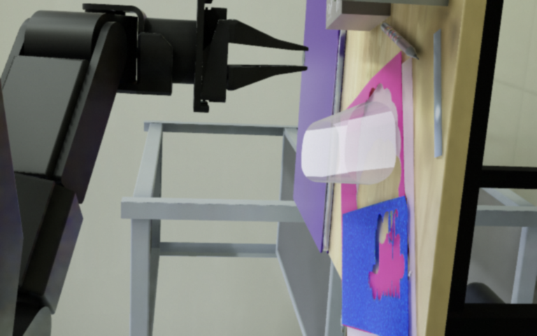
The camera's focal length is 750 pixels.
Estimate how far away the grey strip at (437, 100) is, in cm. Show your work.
Real size: about 11.6 cm
Edge pixels: (437, 30), (438, 156)
Size in pixels = sqrt((438 - 437)^2 + (156 - 30)^2) = 126 px
Depth = focal length * real size / size in pixels = 750 * 11.6 / 126 = 69.0 cm
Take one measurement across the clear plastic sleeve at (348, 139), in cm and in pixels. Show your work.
Real size: about 8.3 cm
Edge pixels: (348, 108), (348, 183)
Size in pixels = 183 - 108 = 75 px
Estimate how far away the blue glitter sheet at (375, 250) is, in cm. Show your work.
Real size: about 15.0 cm
Edge pixels: (375, 203), (375, 333)
Size in pixels = 333 - 203 = 130 px
Depth = focal length * real size / size in pixels = 750 * 15.0 / 130 = 86.5 cm
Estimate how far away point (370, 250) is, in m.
0.895
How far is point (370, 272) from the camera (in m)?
0.903
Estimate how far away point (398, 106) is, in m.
0.801
